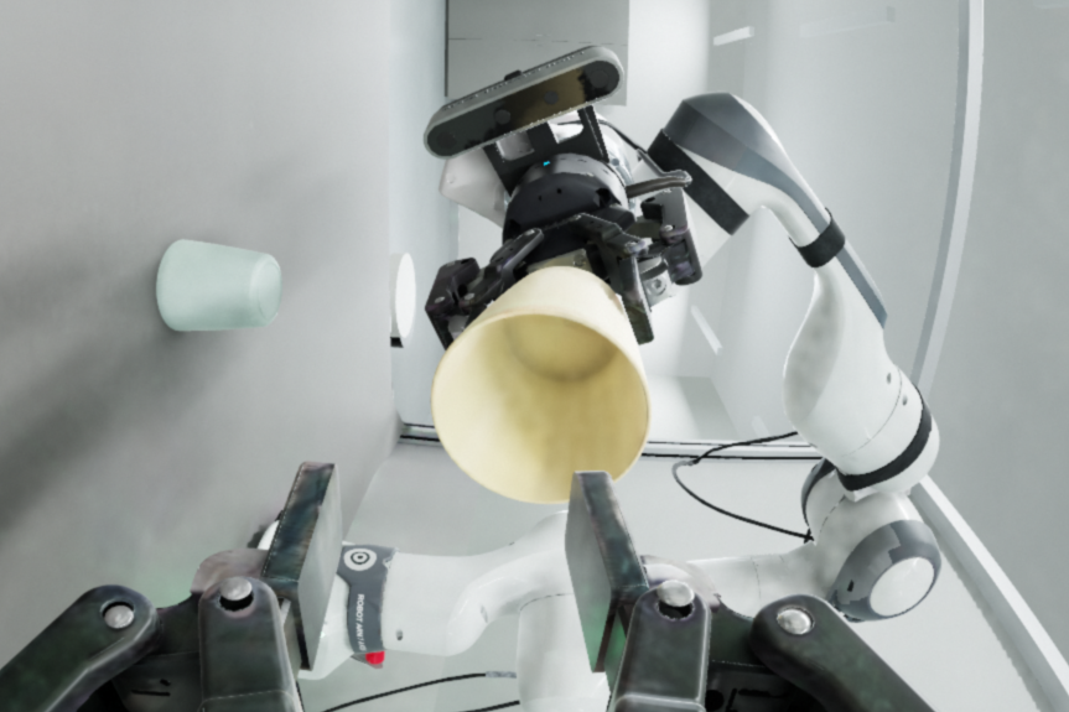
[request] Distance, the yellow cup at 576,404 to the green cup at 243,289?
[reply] Roughly 28.0 cm.
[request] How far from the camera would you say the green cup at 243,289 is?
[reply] Roughly 44.5 cm.
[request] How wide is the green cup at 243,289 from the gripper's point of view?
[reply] Roughly 6.7 cm.
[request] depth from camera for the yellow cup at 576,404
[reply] Roughly 26.6 cm.
